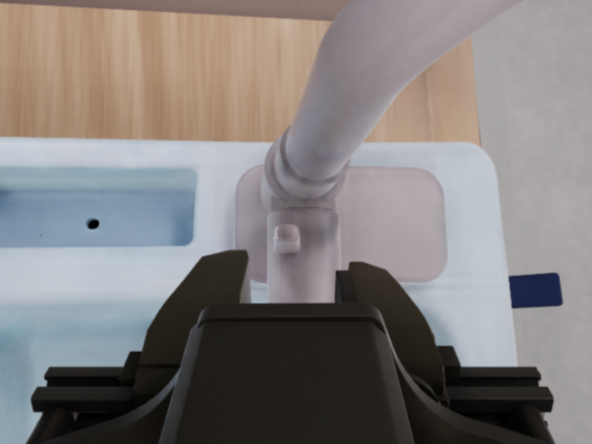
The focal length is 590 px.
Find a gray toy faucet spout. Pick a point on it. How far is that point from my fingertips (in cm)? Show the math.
Where the fingertips would meet: pixel (293, 293), depth ≈ 15.8 cm
Gray toy faucet spout: pixel (386, 61), depth ≈ 10.4 cm
Ahead = object depth - fingertip depth = 10.4 - 15.8 = -5.4 cm
Right of the fingertips ≈ 1.7 cm
Down from the fingertips ≈ -4.8 cm
Total distance = √(ahead² + right² + down²) = √((-5.4)² + 1.7² + (-4.8)²) = 7.4 cm
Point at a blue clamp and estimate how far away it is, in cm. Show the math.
Location: (549, 284)
Opposite edges: (534, 273), (537, 307)
Span in the image = √((537 - 534)² + (307 - 273)²) = 34 px
Physical span ≈ 1.7 cm
Depth = focal length · physical span / span in the image = 590 · 1.7 / 34 = 29.5 cm
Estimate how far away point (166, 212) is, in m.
0.275
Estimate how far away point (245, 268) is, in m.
0.142
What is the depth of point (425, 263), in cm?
23.4
